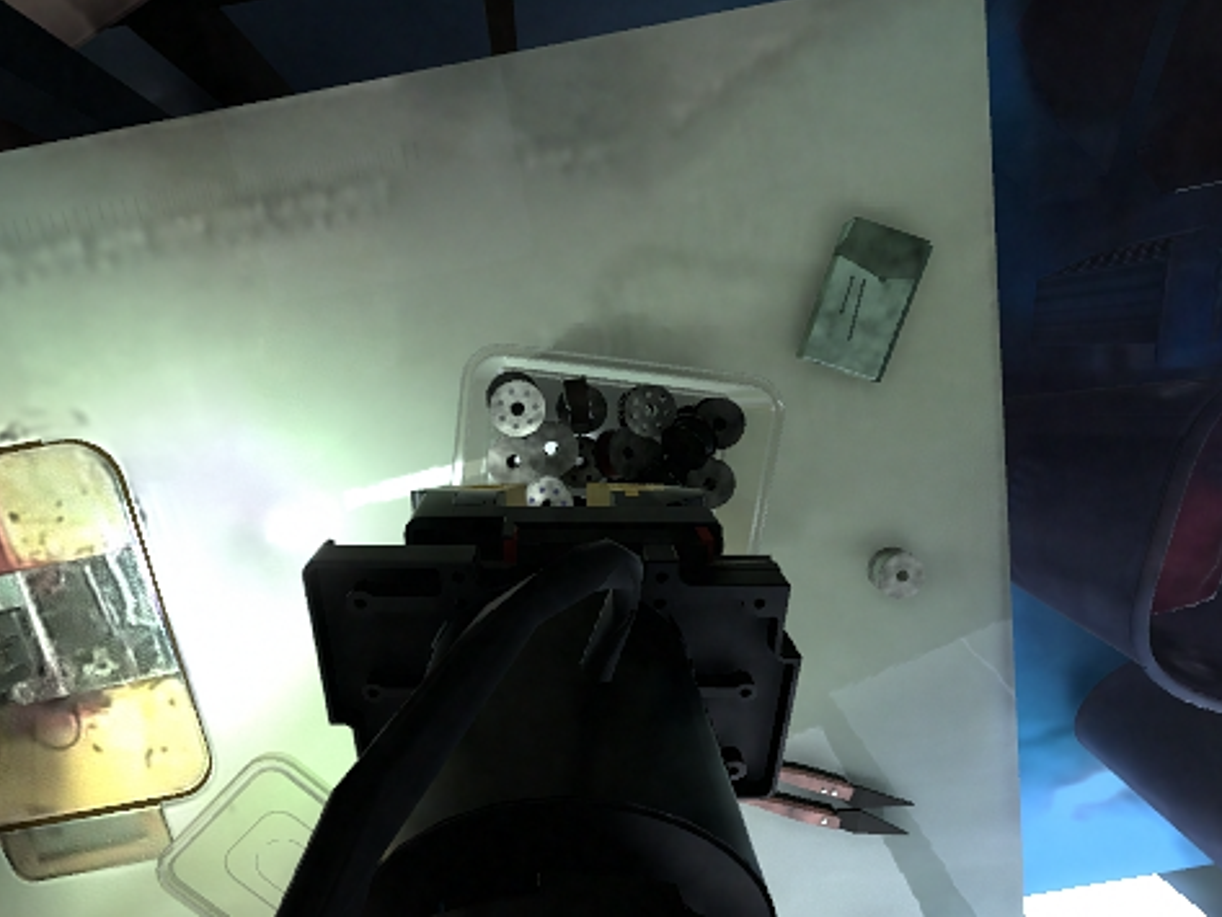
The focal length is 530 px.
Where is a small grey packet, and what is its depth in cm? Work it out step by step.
Position in the image: (879, 308)
Edges: (838, 371), (891, 227)
Apparent size = √((891 − 838)² + (371 − 227)²) = 153 px
Physical size ≈ 6.0 cm
Depth = focal length × physical size / apparent size = 530 × 6.0 / 153 = 20.8 cm
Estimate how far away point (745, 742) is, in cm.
12.3
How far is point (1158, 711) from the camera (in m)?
0.961
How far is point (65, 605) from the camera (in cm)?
23.6
